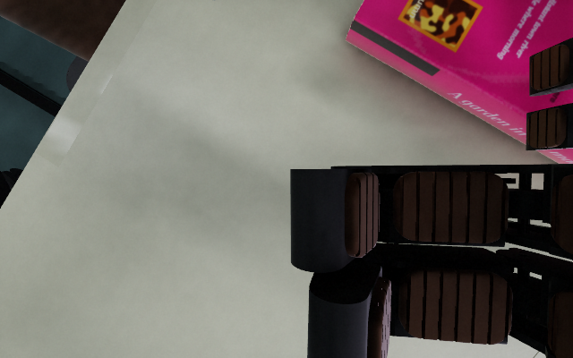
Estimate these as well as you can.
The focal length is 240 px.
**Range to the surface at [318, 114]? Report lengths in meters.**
I'd say 0.182 m.

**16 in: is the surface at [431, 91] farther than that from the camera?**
No.

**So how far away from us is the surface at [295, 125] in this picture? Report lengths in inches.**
That's 7.2 in.

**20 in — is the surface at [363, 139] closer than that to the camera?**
Yes.

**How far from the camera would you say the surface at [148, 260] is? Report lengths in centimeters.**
Estimated at 19.1 cm.

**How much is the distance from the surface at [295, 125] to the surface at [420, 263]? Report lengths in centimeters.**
Close to 13.8 cm.

